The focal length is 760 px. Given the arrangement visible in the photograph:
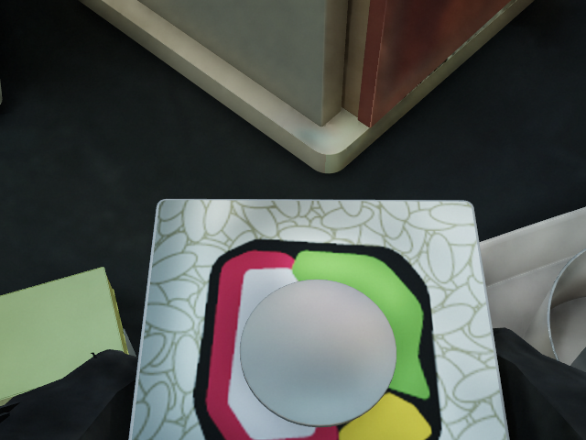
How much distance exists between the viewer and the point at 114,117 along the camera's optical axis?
0.259m

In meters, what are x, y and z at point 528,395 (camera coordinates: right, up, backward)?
(0.023, -0.017, -0.074)

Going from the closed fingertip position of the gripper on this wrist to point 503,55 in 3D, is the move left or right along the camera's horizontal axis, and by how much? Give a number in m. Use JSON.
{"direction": "right", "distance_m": 0.073}

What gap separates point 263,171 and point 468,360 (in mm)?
173

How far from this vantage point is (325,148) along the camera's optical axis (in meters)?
0.237

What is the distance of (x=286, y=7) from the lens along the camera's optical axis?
21.3 centimetres

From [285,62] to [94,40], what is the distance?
87 millimetres

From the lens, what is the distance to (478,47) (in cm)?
27.3

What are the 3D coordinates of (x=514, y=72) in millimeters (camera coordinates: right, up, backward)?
(78, 52, -269)

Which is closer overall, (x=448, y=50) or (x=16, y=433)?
(x=16, y=433)

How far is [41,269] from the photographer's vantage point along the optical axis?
22.6 cm

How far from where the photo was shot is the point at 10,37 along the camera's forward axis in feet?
0.923

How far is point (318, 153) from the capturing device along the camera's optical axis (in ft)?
0.778

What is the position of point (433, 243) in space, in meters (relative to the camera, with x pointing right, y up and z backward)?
(0.016, -0.003, -0.085)

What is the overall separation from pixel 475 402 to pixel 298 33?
0.159 m

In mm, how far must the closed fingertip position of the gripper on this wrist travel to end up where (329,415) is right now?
20

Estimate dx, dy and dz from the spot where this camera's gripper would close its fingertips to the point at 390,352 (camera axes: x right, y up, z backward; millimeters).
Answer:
(8, 4, 17)

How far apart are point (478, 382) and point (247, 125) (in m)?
0.190

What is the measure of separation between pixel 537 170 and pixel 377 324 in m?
0.183

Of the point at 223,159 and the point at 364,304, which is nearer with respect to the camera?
the point at 364,304

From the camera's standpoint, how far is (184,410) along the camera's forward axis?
0.074 m

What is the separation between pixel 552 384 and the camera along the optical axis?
0.074 meters

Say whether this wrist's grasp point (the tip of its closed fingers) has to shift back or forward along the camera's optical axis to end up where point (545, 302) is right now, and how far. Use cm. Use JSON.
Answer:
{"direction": "forward", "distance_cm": 9.1}

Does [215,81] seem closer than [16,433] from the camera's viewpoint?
No

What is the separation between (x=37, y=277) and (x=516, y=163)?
154 millimetres
